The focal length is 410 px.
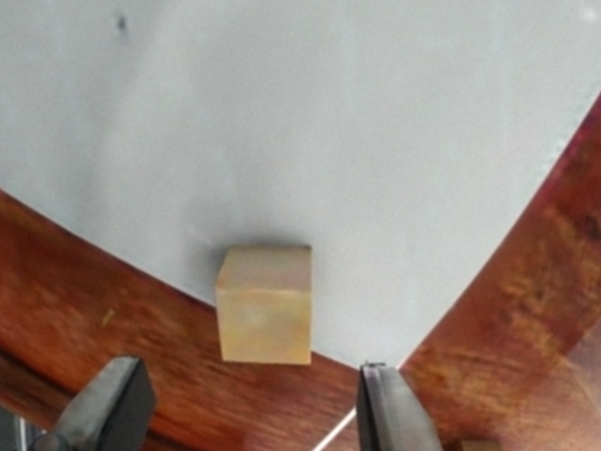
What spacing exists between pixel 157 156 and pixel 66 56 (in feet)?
0.166

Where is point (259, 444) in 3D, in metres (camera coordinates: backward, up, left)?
(-0.196, -0.117, 0.023)

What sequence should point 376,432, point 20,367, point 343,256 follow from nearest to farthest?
point 376,432 → point 343,256 → point 20,367

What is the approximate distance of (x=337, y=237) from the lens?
5.69 inches

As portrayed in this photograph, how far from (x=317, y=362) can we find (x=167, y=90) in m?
0.124

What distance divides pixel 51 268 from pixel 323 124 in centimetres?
12.9

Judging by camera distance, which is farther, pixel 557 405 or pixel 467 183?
pixel 557 405

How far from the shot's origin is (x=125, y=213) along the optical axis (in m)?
0.142

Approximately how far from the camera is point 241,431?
191 mm

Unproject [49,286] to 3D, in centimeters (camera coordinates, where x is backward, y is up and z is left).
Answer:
(-15.8, -2.7, 11.4)

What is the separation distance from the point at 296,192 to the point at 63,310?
0.122 metres

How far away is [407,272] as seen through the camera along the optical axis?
150 millimetres

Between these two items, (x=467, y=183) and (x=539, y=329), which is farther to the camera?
(x=539, y=329)

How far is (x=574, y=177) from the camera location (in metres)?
0.132

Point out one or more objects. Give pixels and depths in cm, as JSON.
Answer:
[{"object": "wooden block", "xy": [268, 315], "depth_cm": 12.2}]

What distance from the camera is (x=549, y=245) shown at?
144 mm

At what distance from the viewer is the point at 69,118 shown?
0.418 feet

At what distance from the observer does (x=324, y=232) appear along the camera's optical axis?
0.144m
